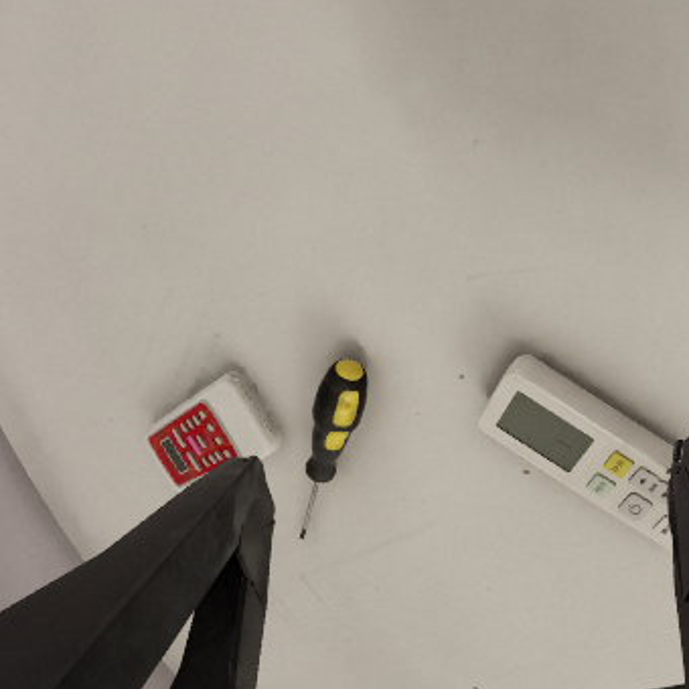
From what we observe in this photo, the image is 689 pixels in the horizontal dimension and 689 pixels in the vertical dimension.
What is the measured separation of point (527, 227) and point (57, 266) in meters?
0.39

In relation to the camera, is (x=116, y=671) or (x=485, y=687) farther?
(x=485, y=687)

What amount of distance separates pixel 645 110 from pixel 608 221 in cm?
4.5

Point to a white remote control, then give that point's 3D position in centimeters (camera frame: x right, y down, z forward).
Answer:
(572,440), at (9.2, 4.0, 22.4)

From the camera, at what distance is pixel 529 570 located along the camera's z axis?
0.29 m

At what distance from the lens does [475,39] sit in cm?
20.4

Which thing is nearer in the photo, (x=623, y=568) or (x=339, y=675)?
(x=623, y=568)

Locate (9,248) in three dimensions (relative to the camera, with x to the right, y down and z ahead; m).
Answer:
(-0.329, -0.087, 0.503)

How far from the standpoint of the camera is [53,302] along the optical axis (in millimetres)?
477

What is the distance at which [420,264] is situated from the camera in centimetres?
25.7

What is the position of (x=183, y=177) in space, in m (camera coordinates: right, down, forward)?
(-0.096, -0.095, 0.325)

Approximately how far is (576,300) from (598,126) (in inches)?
2.78

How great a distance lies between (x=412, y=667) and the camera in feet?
1.26

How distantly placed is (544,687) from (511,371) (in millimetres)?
240

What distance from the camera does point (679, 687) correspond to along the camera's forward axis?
0.923 ft

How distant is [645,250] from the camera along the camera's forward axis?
7.78 inches

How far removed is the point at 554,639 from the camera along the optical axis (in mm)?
299

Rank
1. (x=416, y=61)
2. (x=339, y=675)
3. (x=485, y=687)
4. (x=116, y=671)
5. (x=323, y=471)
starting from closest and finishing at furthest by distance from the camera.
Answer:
(x=116, y=671)
(x=416, y=61)
(x=323, y=471)
(x=485, y=687)
(x=339, y=675)
